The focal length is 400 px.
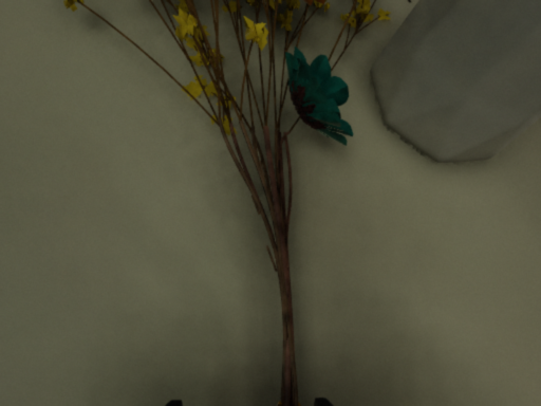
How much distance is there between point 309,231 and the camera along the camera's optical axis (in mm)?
161

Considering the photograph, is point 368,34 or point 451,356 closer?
point 451,356

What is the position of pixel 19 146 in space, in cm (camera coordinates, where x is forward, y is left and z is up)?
(14.5, 9.0, 2.0)

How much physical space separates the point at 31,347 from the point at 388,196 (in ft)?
0.470

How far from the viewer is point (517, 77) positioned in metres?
0.142

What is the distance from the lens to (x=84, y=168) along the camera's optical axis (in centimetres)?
14.8

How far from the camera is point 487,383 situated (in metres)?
0.156

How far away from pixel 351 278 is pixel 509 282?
0.244ft

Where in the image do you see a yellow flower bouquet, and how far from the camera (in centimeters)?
[329,94], 12.9 centimeters

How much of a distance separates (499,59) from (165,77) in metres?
0.127

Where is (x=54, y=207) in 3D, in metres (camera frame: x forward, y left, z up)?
(0.141, 0.075, -0.002)

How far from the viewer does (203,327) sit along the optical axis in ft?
0.455

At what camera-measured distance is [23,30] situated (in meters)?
0.162

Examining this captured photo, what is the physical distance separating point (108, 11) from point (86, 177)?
79mm

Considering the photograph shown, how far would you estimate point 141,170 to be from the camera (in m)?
0.153

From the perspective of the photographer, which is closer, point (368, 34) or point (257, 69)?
point (257, 69)

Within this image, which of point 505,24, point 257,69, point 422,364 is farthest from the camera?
point 257,69

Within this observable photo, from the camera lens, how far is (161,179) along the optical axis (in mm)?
154
